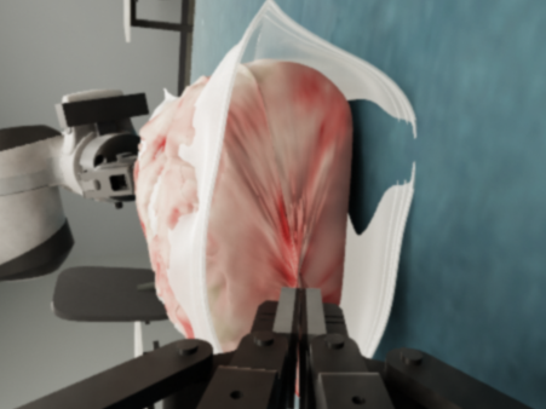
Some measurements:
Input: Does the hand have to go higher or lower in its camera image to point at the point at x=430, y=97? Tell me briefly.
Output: In the picture, up.
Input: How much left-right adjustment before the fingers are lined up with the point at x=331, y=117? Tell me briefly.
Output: It comes to 0.013 metres right.
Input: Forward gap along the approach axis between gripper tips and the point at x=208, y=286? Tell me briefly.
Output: Around 0.023 metres forward.
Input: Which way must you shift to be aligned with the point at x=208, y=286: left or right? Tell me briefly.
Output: The point at x=208, y=286? left.
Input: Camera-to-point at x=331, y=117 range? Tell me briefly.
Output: 0.195 metres from the camera.
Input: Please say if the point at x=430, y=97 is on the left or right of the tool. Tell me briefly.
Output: Right for the point at x=430, y=97.
